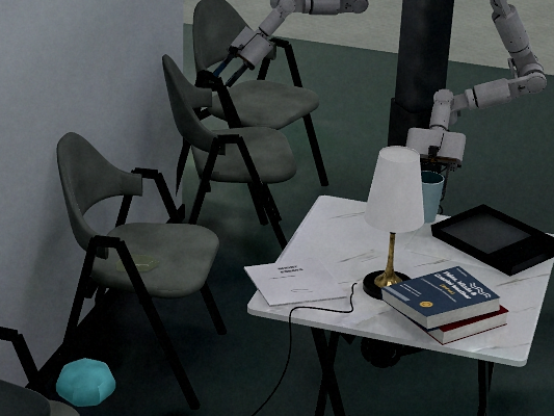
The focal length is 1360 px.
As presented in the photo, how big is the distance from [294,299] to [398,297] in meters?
0.283

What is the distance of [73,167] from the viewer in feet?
13.928

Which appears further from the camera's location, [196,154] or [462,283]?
[196,154]

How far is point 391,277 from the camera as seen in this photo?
3.526 metres

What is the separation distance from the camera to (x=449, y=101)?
154.00 inches

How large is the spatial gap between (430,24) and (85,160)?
3.823 ft

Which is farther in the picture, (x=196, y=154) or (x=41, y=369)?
(x=196, y=154)

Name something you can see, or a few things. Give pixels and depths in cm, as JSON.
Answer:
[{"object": "red book", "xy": [480, 321], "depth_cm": 336.3}, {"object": "white thin book", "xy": [278, 281], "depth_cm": 355.8}, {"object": "thick blue book", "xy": [423, 302], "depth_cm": 333.7}, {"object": "black tray", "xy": [502, 245], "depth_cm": 376.1}, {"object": "table lamp", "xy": [391, 182], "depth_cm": 336.1}]

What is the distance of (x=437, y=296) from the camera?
132.40 inches

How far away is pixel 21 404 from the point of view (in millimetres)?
2621

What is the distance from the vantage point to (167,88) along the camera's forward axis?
4.871 m

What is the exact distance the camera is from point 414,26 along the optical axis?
13.703 feet

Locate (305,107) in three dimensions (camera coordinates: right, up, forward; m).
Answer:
(0.113, 0.403, 5.465)

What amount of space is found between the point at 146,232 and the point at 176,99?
590 millimetres

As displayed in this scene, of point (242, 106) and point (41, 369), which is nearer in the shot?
point (41, 369)

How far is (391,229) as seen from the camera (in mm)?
3396

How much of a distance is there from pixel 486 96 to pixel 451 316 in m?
0.858

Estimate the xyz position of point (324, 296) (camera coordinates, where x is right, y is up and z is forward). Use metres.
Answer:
(0.123, -0.228, 3.495)
